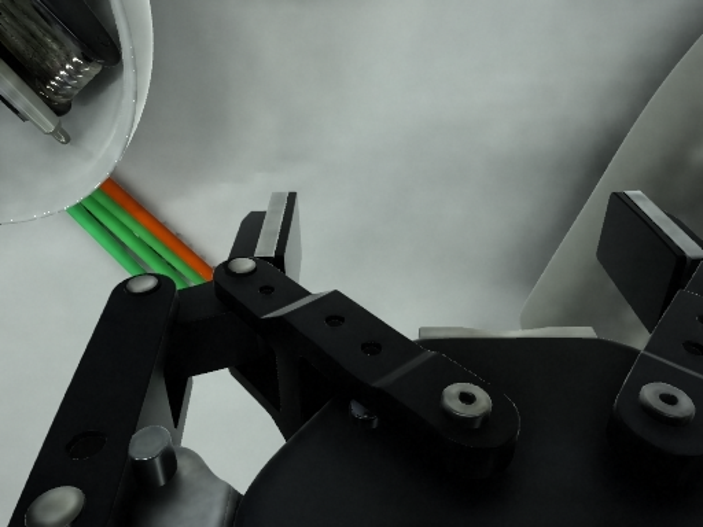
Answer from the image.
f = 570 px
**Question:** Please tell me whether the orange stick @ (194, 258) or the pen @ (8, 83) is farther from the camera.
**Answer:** orange stick

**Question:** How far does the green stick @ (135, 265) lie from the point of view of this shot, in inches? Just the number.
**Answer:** 13.1

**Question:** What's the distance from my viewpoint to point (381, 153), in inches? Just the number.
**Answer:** 11.3

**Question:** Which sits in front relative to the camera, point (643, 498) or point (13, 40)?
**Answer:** point (643, 498)

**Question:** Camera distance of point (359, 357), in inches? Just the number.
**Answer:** 3.3

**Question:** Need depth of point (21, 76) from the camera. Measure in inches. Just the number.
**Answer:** 8.8

